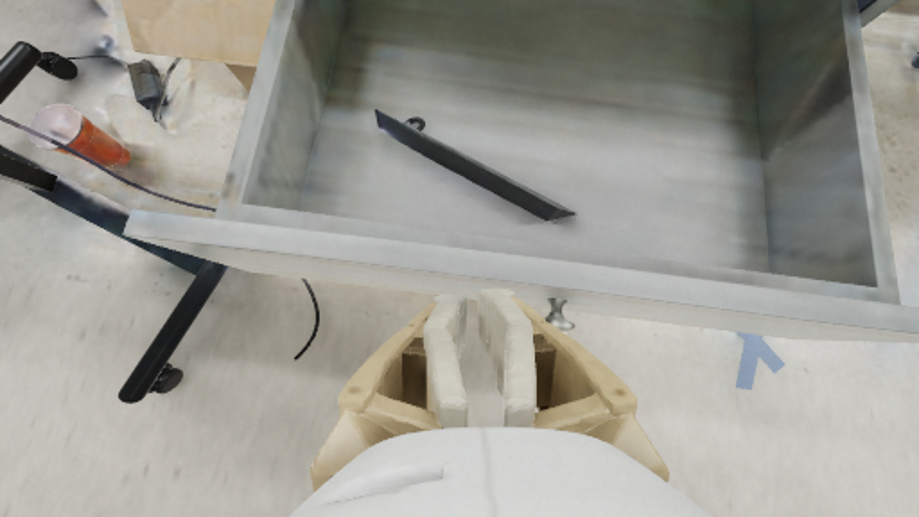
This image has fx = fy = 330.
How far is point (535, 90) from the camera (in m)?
0.38
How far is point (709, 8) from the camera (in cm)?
41.8
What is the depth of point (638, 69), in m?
0.40
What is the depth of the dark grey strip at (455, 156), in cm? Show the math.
True span ≈ 21.3 cm
Edge pixels: (375, 109), (559, 217)
Span in pixels = √((559 - 375)² + (217 - 109)²) = 213 px
Depth = focal length × true span / span in pixels = 330 × 21.3 / 213 = 33.0 cm
